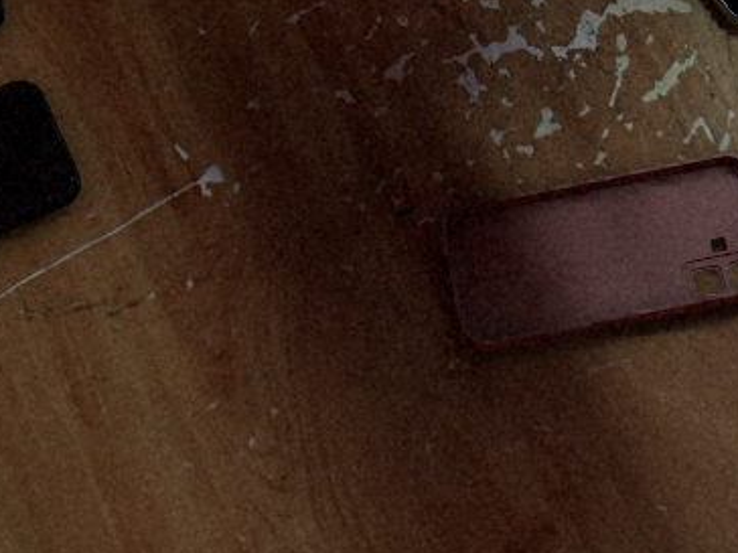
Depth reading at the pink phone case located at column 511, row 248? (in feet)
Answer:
4.3 ft
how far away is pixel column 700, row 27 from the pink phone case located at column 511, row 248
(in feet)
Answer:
0.5 ft
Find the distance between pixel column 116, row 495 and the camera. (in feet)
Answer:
4.1 ft
